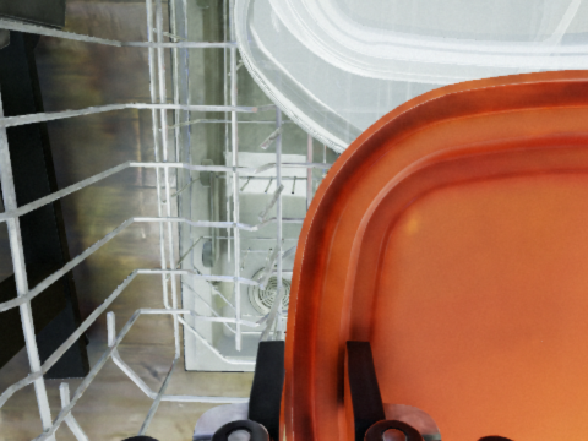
**Question:** Depth to the point at (490,276), please.
**Answer:** The camera is 15 centimeters from the point at (490,276).

**Question:** Looking at this photo, would you say the dishwasher rack @ (213,249) is nearer to the camera than the point at (516,132)?
**Answer:** No

**Question:** How much more distant than the point at (317,410) is the point at (43,347)?
**Answer:** My estimate is 74 centimeters.

**Question:** How far off is the point at (564,192) from whoever took this picture?
**Answer:** It's about 15 centimeters away.

**Question:** please estimate depth for the point at (566,170)
**Answer:** Maybe 15 centimeters.

**Question:** How far into the scene is the point at (178,203), counting from the camera?
**Answer:** Maybe 74 centimeters.

